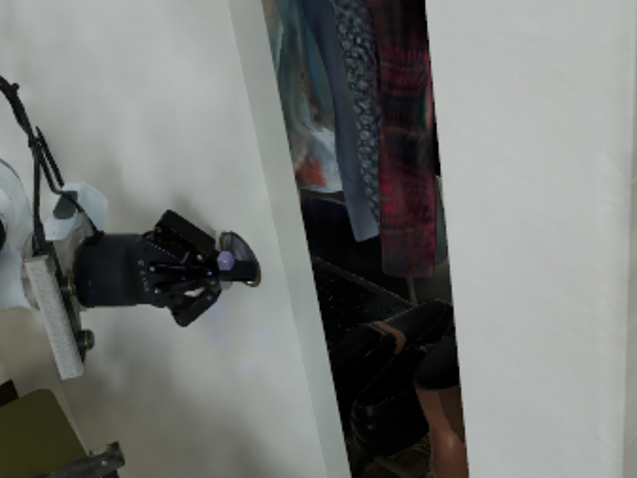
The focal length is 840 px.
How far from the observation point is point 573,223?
48.2 cm

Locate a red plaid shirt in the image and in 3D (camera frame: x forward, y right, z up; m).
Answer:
(403,112), at (0.877, 0.091, 0.136)

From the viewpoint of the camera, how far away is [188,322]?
0.870m

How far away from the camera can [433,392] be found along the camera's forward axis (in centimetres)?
102.6

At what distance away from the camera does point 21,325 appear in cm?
183.3

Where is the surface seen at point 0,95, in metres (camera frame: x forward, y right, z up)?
(1.136, -0.431, 0.198)

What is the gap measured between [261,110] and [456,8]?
276 mm

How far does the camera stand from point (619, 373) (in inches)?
20.26

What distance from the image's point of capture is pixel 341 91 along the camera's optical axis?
0.909 m

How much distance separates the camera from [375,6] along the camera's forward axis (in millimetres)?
829

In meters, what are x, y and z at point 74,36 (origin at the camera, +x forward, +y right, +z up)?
(0.882, -0.259, 0.217)

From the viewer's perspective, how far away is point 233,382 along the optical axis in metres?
1.007

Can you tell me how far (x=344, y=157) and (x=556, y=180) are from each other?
0.487 metres
